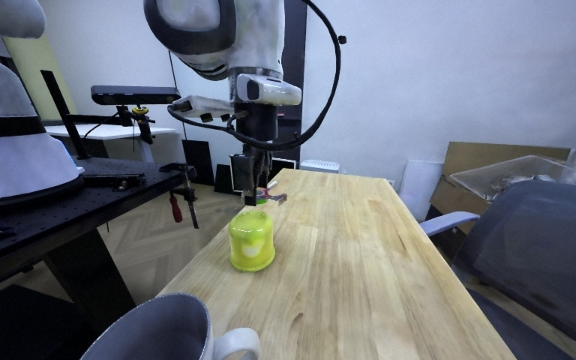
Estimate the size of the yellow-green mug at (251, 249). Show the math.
Physical size ~ 11.7 cm
Edges: (249, 210), (253, 271)
Apparent size = sqrt((253 - 249)**2 + (271 - 210)**2) = 61 px
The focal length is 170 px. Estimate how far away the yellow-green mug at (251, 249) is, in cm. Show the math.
Depth = focal length * physical size / apparent size = 170 * 11.7 / 61 = 32.6 cm
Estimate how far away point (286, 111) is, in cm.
173.4
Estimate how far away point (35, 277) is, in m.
1.042
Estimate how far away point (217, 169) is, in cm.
216.5
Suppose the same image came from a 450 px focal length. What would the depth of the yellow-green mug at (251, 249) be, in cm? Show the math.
Depth = focal length * physical size / apparent size = 450 * 11.7 / 61 = 86.3 cm
